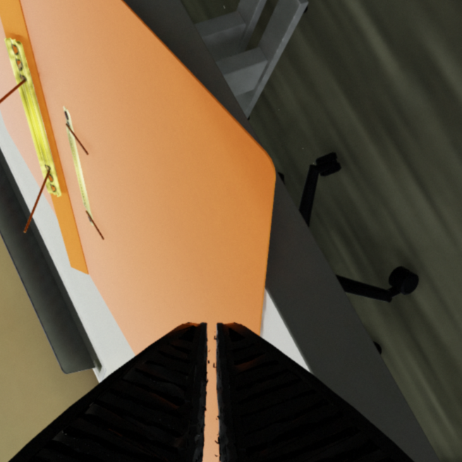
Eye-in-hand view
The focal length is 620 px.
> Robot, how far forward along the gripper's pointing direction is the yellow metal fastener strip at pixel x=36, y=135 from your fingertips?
319 millimeters more.
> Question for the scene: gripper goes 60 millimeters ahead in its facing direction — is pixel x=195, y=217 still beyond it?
yes
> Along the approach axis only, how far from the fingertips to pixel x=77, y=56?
Estimated 207 millimeters.
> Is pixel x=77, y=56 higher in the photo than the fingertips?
Yes.
